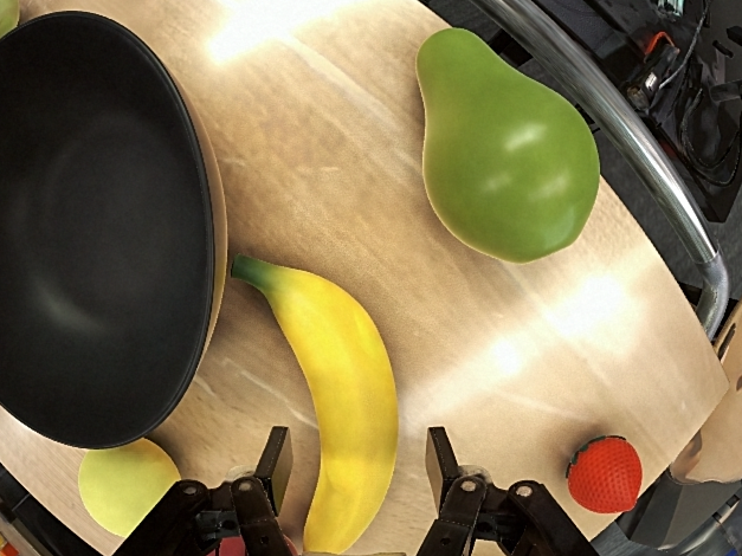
### How far above or below the gripper's pointing line does the point at (47, 279) sit in the in-hand camera? Roughly is fine.
up 3 inches

### Give me the fingertip distance to the point at (431, 291). Roughly is fine.
3 inches

### Hey, is the point at (439, 385) within 4.2 inches of your fingertips right now?
yes

### How much do the fingers need to go left or right to get in line with the point at (47, 279)? Roughly is fine.
left 7 inches

